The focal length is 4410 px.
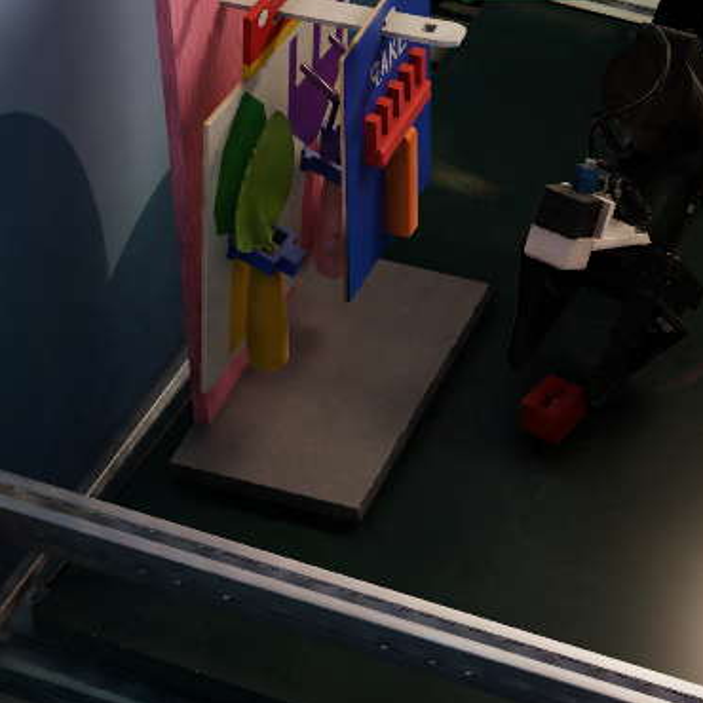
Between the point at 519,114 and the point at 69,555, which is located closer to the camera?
the point at 69,555

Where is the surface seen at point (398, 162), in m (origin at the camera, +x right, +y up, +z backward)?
(0.029, 0.116, -2.712)

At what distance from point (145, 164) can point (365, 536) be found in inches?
11.52

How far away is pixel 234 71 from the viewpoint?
8.963 feet

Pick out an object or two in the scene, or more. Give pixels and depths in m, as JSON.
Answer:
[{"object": "thin rectangular panel", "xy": [375, 69], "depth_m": 2.652}, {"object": "clip", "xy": [287, 265], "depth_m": 2.733}, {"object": "red block", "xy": [546, 403], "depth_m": 2.823}, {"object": "green toy trowel", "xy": [268, 204], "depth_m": 2.740}]

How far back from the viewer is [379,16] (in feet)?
8.638

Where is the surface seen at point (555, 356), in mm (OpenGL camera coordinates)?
(134, -3, -2886)

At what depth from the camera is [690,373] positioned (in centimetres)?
286.7

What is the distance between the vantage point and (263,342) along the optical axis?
2782 mm

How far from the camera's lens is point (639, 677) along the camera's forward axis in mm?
2533

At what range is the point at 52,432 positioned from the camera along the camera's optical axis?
2.841 meters

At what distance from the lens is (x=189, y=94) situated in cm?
266.8

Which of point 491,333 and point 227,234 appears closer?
point 227,234

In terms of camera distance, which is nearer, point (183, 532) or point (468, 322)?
point (183, 532)

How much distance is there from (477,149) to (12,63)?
505 mm

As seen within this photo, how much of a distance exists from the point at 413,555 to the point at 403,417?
0.114 metres

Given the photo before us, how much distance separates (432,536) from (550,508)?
0.078 metres

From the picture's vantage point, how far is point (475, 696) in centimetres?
265.7
